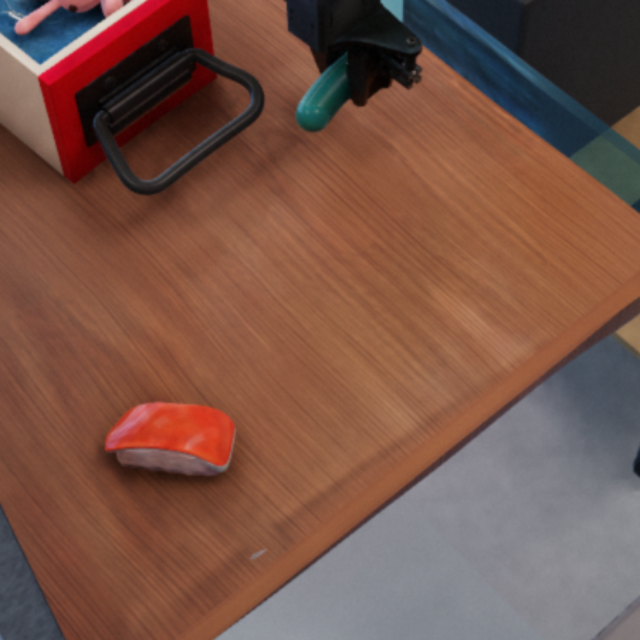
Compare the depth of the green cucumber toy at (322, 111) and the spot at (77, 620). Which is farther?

the green cucumber toy at (322, 111)

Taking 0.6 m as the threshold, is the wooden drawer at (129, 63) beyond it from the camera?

yes

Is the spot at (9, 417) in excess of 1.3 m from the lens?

no

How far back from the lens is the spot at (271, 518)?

0.692 m

